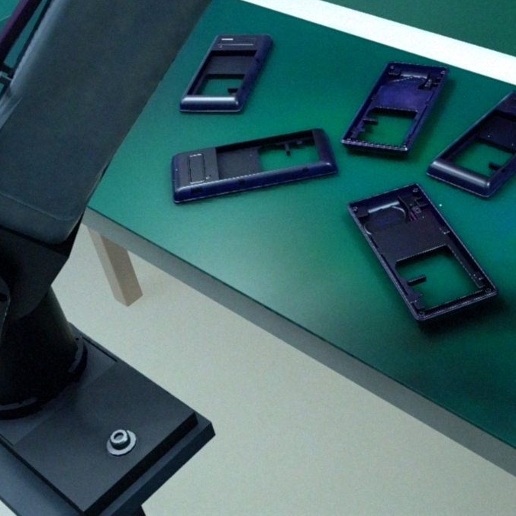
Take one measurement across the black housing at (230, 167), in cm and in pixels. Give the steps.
Actual size ≈ 12.3 cm
Edges: (171, 179), (332, 149)
Size in the image = √((332 - 171)² + (179 - 149)²) = 164 px
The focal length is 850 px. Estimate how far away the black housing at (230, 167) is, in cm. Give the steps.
Depth = focal length · actual size / size in the image = 850 · 12.3 / 164 = 63.8 cm
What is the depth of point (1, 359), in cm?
44.3
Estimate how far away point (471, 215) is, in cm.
59.5
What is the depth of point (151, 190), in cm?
65.0
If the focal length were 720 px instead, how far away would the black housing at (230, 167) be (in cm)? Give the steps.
Depth = focal length · actual size / size in the image = 720 · 12.3 / 164 = 54.0 cm
